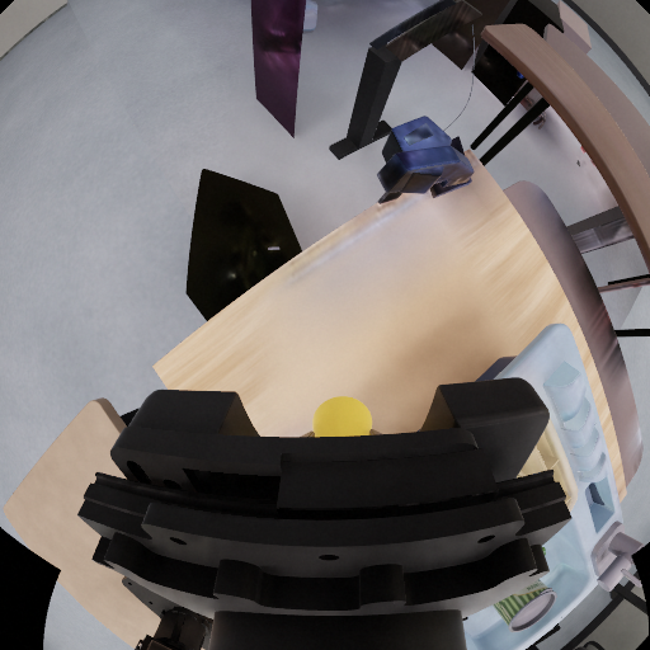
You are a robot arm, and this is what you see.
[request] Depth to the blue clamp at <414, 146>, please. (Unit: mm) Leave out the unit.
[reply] 198
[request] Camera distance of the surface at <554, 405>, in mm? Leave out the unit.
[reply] 182
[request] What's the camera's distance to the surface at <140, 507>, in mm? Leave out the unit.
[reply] 37
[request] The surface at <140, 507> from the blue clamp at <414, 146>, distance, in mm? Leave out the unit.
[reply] 248
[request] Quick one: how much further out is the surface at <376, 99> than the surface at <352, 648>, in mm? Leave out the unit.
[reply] 683
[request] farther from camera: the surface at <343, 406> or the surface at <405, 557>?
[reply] surface at <343, 406>
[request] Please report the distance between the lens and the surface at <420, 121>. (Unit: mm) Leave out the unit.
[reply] 201
